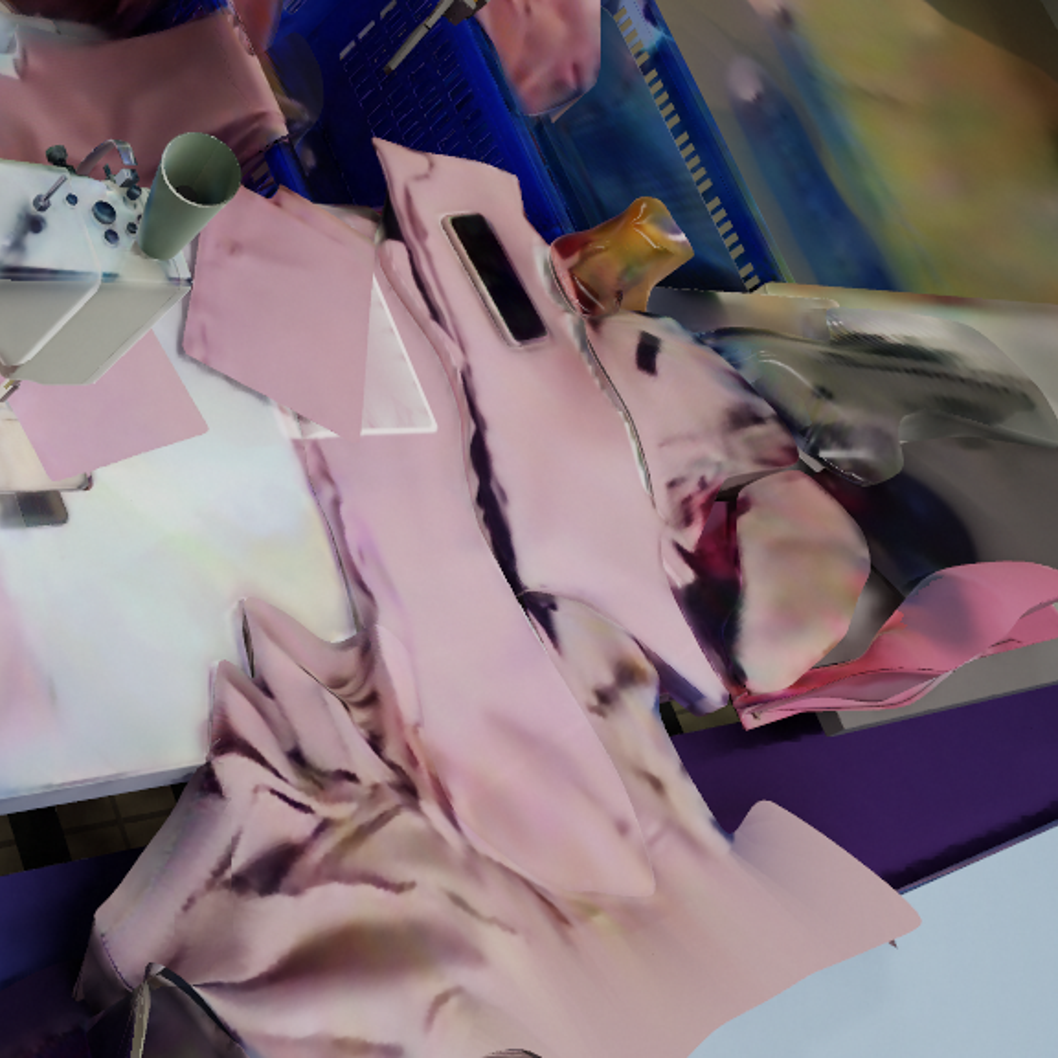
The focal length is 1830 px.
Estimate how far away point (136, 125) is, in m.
2.027
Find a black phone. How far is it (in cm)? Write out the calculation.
Location: (469, 234)
Opposite edges: (458, 213), (531, 345)
Size in the image = √((531 - 458)² + (345 - 213)²) = 151 px
Actual size ≈ 15.3 cm
Distance from the camera = focal length · actual size / size in the image = 1830 · 15.3 / 151 = 185.4 cm
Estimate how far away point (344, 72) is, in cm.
253.0
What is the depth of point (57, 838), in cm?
208.0
